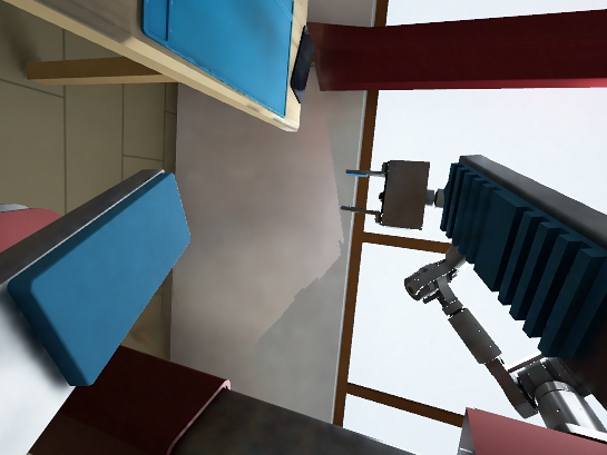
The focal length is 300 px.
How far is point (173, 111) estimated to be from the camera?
4.614 feet

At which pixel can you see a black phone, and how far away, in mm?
(303, 69), 686 mm

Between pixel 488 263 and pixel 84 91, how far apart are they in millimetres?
1347

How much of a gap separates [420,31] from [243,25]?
32.82 inches

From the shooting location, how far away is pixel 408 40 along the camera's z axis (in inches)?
39.91

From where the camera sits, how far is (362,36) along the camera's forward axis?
1.074 m

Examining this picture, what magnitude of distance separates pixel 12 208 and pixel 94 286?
36.58 inches

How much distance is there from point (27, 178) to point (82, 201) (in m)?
0.177

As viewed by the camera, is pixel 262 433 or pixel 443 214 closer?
pixel 443 214

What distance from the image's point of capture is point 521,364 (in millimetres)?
614

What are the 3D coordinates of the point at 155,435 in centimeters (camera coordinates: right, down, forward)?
(-19.0, 26.9, 40.4)

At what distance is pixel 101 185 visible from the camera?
114.8cm

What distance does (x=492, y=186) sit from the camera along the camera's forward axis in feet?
0.200

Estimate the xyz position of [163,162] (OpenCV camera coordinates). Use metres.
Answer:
(-0.645, -0.304, 1.396)

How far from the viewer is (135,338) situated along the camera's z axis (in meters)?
1.396

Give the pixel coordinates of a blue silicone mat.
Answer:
[218, 32]

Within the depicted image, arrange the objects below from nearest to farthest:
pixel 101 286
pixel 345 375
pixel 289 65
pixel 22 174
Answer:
pixel 101 286
pixel 289 65
pixel 22 174
pixel 345 375

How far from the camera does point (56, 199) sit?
1.016 meters

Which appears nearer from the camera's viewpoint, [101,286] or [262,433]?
[101,286]
